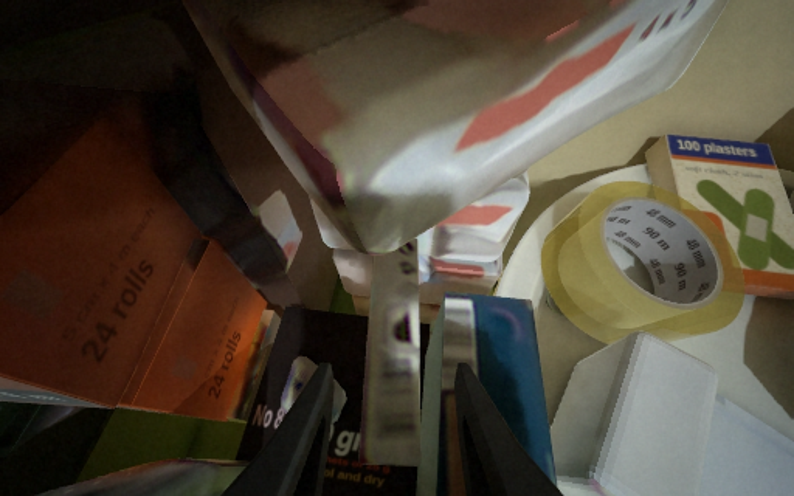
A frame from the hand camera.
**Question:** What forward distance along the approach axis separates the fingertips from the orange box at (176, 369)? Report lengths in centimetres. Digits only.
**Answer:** 2.9

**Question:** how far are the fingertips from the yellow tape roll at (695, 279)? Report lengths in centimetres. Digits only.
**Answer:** 22.8

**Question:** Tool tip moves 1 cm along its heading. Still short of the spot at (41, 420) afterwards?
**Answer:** yes

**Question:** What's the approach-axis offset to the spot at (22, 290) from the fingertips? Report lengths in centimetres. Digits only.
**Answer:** 0.5

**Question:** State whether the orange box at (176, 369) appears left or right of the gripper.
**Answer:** left

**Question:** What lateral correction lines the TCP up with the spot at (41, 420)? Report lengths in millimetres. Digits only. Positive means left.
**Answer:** 187

